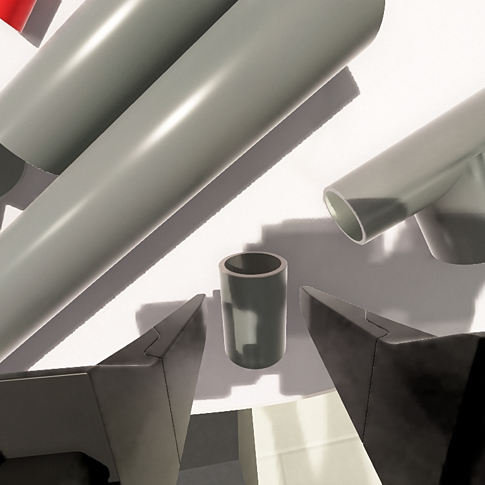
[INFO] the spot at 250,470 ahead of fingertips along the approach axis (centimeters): 5
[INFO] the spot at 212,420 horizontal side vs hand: left
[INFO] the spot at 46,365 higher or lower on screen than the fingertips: lower
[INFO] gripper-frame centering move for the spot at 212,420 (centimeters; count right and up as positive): (-3, -15)
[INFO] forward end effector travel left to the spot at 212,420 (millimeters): 52
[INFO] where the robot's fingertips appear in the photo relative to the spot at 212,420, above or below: above
